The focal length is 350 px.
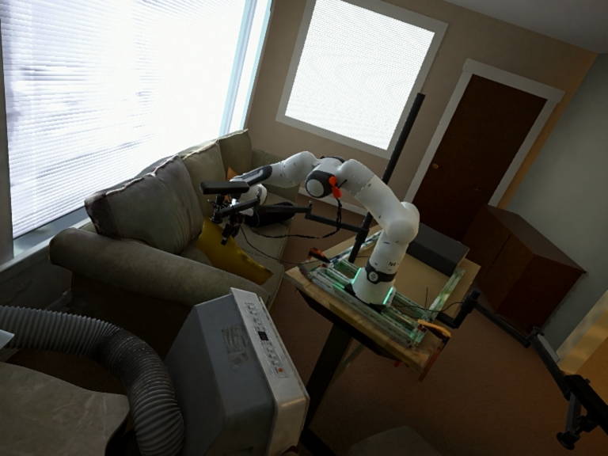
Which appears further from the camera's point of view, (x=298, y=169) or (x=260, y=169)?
(x=260, y=169)

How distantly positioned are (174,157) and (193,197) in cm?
25.5

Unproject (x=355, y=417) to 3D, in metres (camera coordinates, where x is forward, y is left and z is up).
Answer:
(1.946, -0.287, -1.051)

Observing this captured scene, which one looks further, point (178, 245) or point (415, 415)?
point (415, 415)

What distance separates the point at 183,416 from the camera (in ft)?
3.482

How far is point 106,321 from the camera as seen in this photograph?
173.3 cm

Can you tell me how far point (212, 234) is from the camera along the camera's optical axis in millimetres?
1667

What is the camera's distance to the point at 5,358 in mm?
1640

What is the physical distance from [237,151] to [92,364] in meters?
1.844

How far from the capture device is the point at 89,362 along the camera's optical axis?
5.760ft

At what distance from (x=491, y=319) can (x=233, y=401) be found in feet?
3.301

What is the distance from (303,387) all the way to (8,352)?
1552 millimetres

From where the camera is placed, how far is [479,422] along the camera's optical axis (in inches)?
86.16

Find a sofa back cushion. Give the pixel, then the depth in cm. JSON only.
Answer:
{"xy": [146, 205], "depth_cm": 160.2}

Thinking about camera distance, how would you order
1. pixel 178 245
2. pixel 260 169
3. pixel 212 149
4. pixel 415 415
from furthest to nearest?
pixel 212 149 > pixel 415 415 > pixel 178 245 > pixel 260 169

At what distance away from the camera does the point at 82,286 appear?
1.667m

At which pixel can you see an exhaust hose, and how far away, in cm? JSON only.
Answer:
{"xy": [122, 355], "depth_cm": 115.1}

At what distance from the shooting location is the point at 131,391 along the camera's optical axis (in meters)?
1.044

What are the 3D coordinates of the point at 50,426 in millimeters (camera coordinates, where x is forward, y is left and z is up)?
(942, 681, -532)
